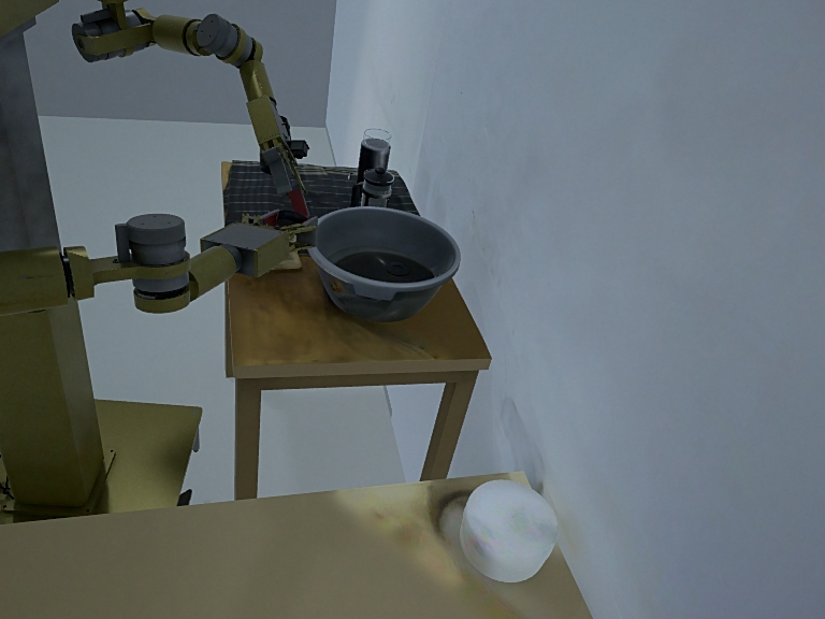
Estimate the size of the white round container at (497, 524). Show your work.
Physical size ≈ 14.0 cm
Opposite edges: (485, 574), (529, 486)
Size in the image = √((529 − 485)² + (574 − 486)²) = 98 px
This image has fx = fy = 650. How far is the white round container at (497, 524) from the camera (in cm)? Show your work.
Distance = focal length × physical size ÷ size in the image = 650 × 14.0 ÷ 98 = 92.9 cm
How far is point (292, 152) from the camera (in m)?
1.126
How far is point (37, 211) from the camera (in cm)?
102.3
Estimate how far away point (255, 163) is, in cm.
178.6
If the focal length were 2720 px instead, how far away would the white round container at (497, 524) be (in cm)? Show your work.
Distance = focal length × physical size ÷ size in the image = 2720 × 14.0 ÷ 98 = 388.6 cm
